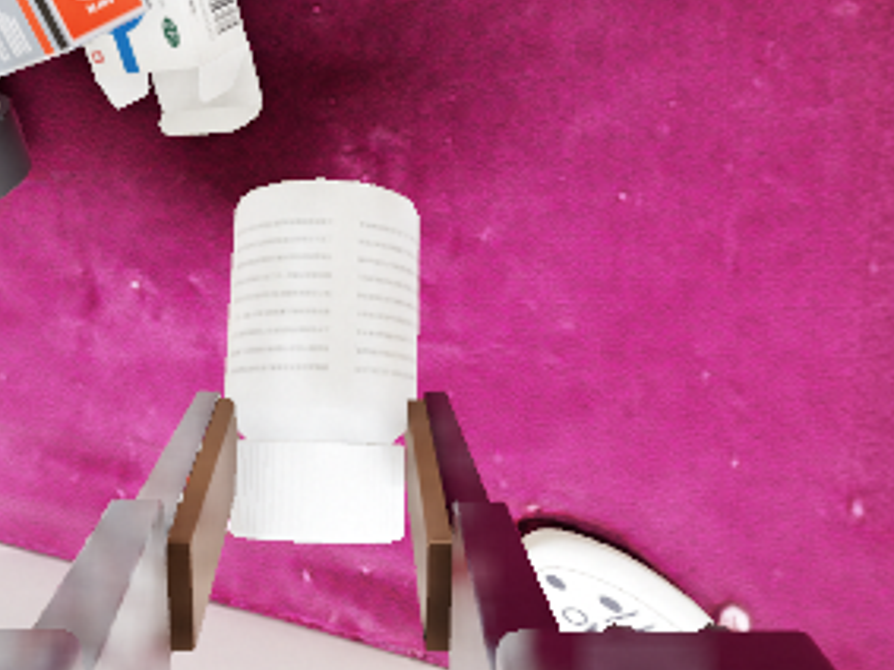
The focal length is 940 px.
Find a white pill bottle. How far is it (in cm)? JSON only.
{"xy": [345, 355], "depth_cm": 14.9}
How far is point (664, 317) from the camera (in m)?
0.246
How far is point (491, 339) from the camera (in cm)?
26.7
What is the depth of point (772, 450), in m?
0.257
